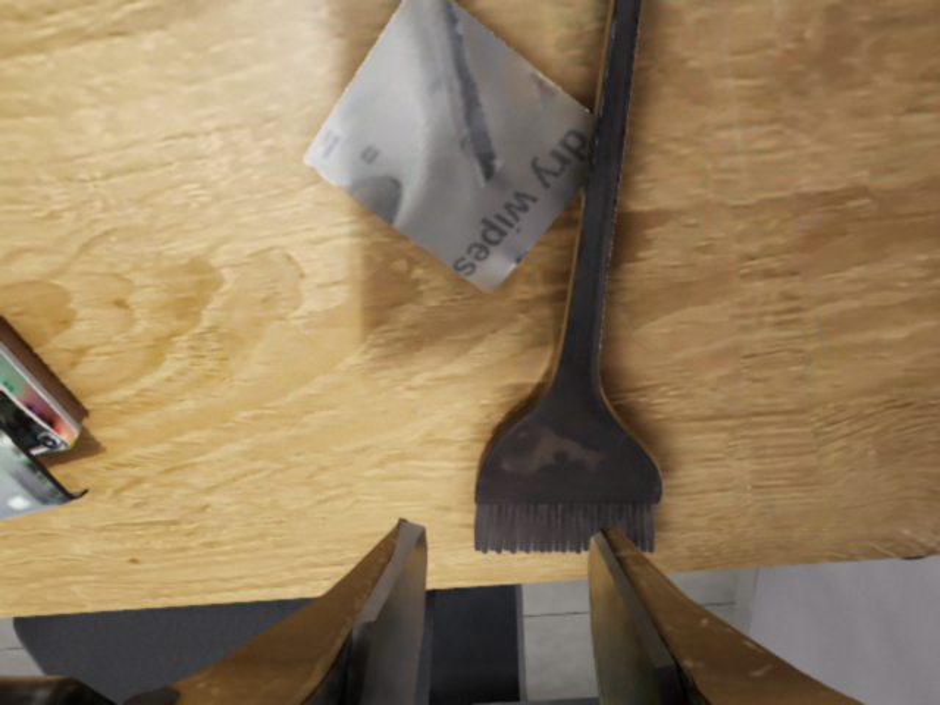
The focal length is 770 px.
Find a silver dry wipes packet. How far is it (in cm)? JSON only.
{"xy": [488, 128], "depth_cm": 15.8}
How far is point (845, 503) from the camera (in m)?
0.231
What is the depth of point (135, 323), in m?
0.193
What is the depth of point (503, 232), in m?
0.174
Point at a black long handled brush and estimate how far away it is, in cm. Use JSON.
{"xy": [572, 432], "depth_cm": 20.3}
